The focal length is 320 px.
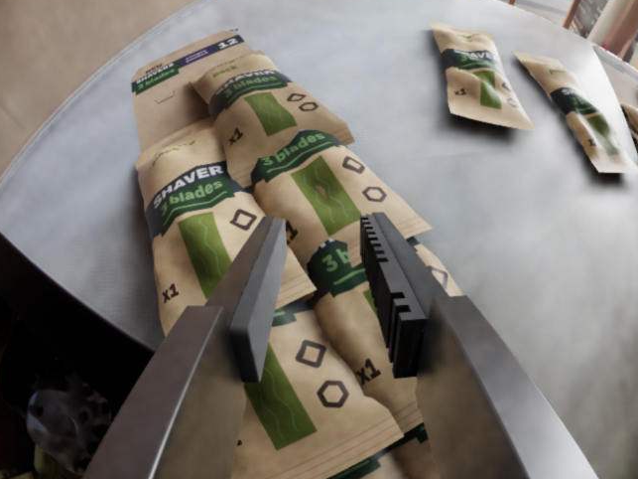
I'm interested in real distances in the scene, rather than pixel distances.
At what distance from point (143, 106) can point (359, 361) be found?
253 millimetres

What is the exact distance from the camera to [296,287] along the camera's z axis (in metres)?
0.124

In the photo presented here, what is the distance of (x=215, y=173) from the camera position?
6.11 inches

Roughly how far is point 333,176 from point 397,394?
0.311 ft

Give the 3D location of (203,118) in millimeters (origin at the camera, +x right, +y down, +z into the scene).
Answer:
(-82, -87, 209)

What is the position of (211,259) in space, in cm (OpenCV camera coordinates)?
(-4.2, 0.8, 12.2)

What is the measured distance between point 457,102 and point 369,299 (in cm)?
15.6

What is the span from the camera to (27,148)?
0.226m

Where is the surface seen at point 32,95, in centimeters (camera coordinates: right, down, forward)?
(-28.2, -14.5, 20.5)

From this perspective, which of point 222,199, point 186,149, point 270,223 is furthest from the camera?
point 186,149

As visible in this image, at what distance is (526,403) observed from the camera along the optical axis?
2.3 cm

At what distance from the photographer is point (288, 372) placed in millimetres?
104

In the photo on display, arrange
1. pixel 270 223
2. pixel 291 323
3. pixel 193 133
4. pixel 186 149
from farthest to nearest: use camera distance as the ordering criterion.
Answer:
pixel 193 133 → pixel 186 149 → pixel 291 323 → pixel 270 223

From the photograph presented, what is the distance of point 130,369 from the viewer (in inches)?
5.41

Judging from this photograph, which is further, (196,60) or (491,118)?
(196,60)

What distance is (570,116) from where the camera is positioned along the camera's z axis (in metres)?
0.188

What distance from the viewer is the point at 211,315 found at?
0.132 feet

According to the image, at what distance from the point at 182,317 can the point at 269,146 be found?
0.131 m

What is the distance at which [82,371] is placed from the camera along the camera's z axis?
0.138m

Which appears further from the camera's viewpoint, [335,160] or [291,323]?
[335,160]

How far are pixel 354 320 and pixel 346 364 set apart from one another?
0.054 feet

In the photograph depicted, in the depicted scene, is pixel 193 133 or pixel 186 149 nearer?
pixel 186 149

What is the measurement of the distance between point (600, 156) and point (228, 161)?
25.7 cm
